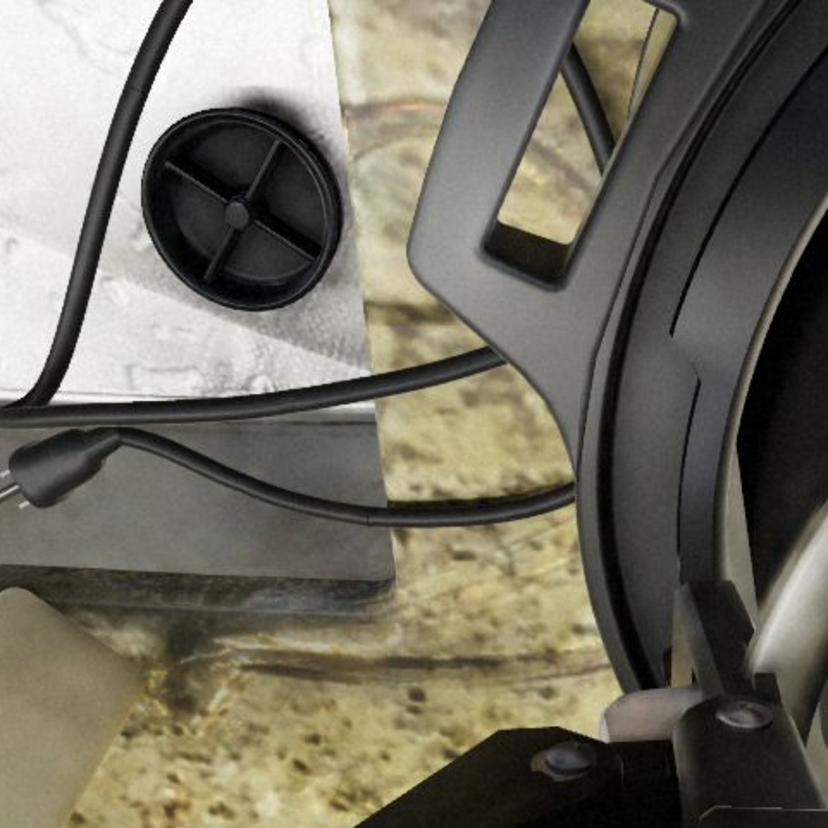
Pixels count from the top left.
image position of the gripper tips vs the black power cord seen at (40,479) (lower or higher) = lower
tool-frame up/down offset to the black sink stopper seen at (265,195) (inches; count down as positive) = -1.0
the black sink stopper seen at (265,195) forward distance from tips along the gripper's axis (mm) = 397
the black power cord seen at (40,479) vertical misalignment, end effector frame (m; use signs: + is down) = 0.059
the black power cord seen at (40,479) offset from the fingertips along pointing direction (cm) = 27.9
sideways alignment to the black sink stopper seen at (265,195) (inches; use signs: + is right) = -5.4
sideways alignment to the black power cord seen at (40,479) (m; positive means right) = -0.197
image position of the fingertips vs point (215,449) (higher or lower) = lower
